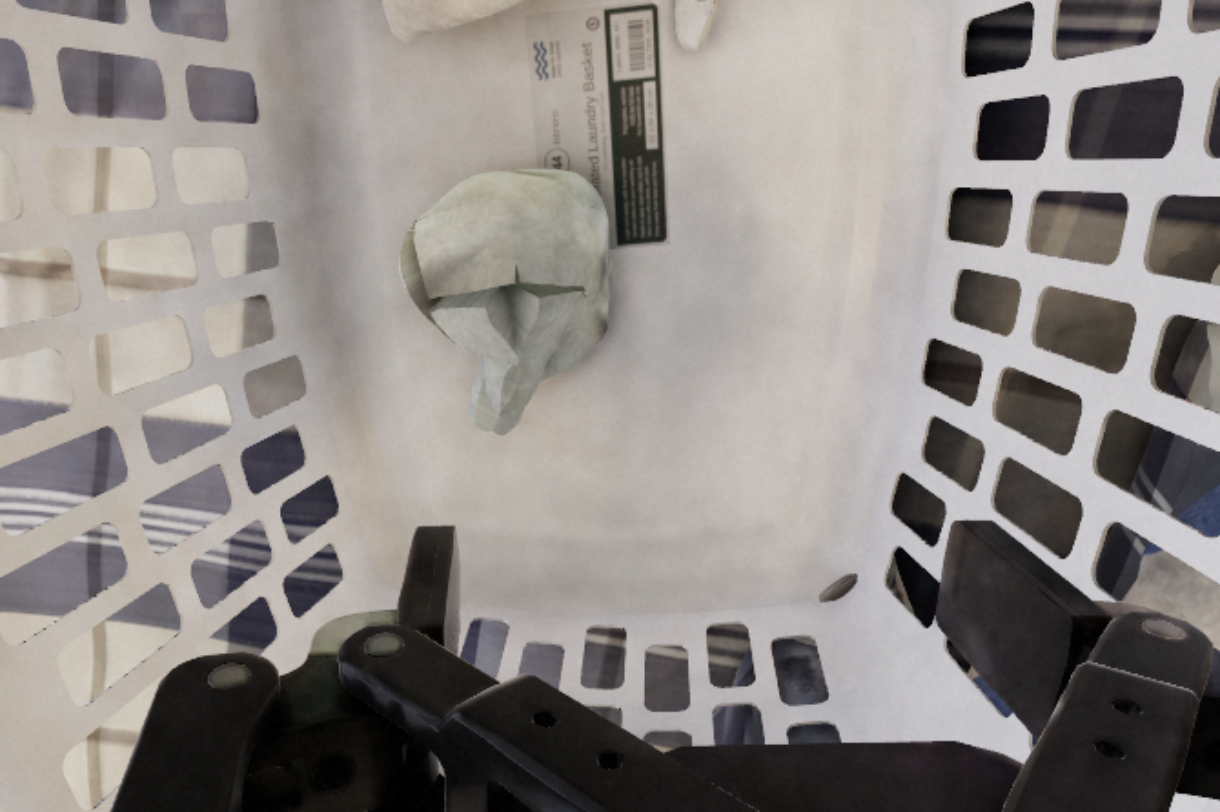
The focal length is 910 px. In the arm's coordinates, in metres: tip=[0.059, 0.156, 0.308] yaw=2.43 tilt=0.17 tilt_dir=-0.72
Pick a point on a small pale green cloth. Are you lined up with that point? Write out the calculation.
Small pale green cloth: at (528, 281)
Spot straight below the gripper: (679, 294)
Error right in the picture ≈ -0.066 m
Error up in the picture ≈ 0.015 m
Picture right, in the arm's axes = (cos(yaw), sin(yaw)) = (cos(2.43), sin(2.43)) = (-0.757, 0.653)
Picture up, in the arm's axes = (-sin(yaw), cos(yaw)) = (-0.653, -0.757)
Move = error right · picture right + error up · picture up = -0.066 · (-0.757, 0.653) + 0.015 · (-0.653, -0.757) = (0.040, -0.054) m
Goal = tip + move = (0.059, 0.156) + (0.040, -0.054) = (0.099, 0.102) m
Length of the move = √(0.040² + (-0.054)²) = 0.067 m
Lined up (within 0.02 m)? 0.067 ≥ 0.02, so no
